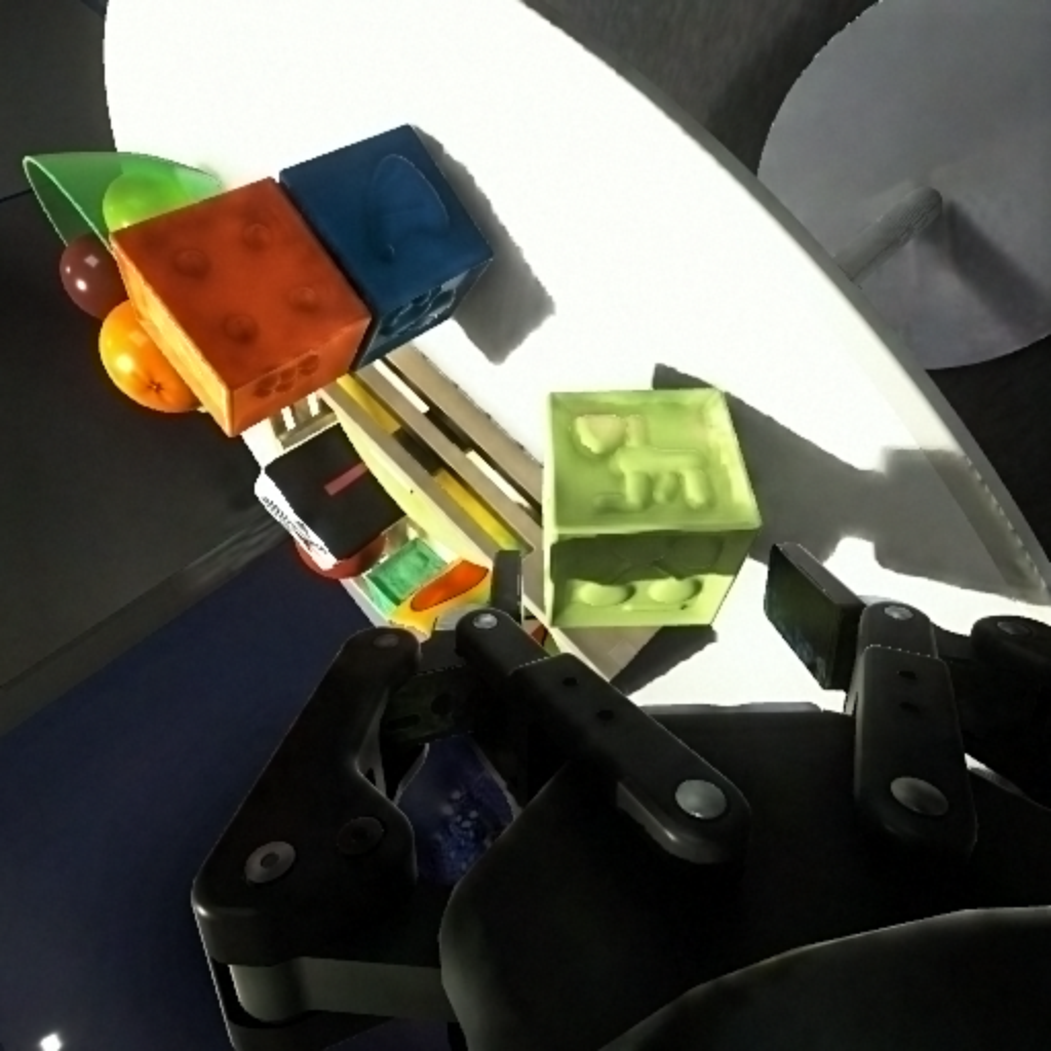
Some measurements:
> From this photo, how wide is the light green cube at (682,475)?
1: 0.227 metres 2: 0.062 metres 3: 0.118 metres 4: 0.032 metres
2
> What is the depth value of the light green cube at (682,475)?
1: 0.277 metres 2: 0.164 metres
2
